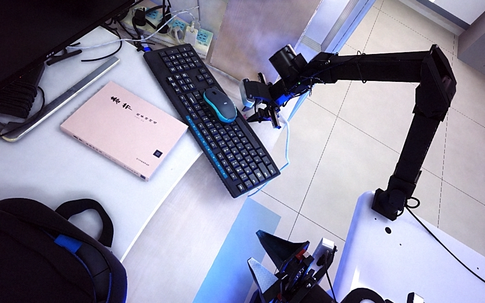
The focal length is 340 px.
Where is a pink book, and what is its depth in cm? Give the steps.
Location: (135, 147)
Opposite edges: (83, 103), (168, 154)
Size in pixels = sqrt((168 - 83)**2 + (154 - 103)**2) = 99 px
Real size ~ 21.4 cm
Depth = focal length * real size / size in pixels = 340 * 21.4 / 99 = 73.5 cm
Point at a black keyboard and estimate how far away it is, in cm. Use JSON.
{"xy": [228, 145], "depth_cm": 79.9}
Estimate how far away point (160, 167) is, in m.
0.736
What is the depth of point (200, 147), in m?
0.795
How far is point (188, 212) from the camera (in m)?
0.765
